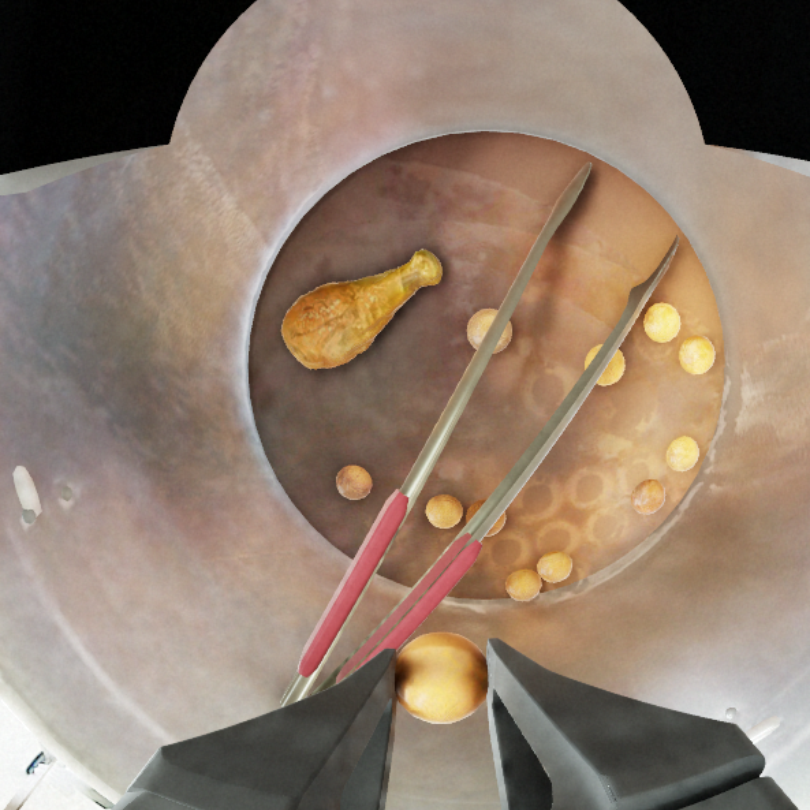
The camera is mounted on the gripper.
distance camera the chicken drumstick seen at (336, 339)
[centimetres] Just the number.
Answer: 24.3
Is the chicken drumstick located at the right of the gripper, in this picture?
Answer: no
